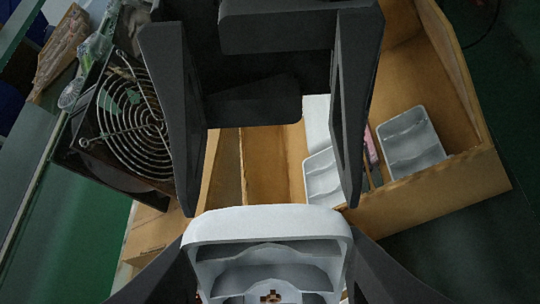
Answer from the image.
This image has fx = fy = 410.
At what distance from the camera does the black fan at (131, 138) appear? Measure in cm. Return JSON.
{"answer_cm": 36.3}
Checking: how far is the point at (353, 127) from my camera right now? Measure in cm. Return JSON.
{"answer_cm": 15.3}
The point at (180, 225) is how far from the camera? Measure in cm. Return JSON.
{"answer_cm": 38.9}
How far is it from the point at (13, 198) over to the black fan at (131, 138)? Measure in cm. Return JSON.
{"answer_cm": 73.6}
Distance of the point at (13, 198) from the lens? Measure in cm. Return JSON.
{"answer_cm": 92.5}
How far back from the lens is the point at (426, 186)? Measure in cm. Return JSON.
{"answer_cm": 25.0}
How far apart, point to point, are the point at (426, 186) and the point at (218, 145)? Measure in cm. Return JSON.
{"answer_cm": 22.9}
How much more distant than the point at (218, 145) is the point at (531, 43)? Measure in cm. Return JSON.
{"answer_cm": 74.2}
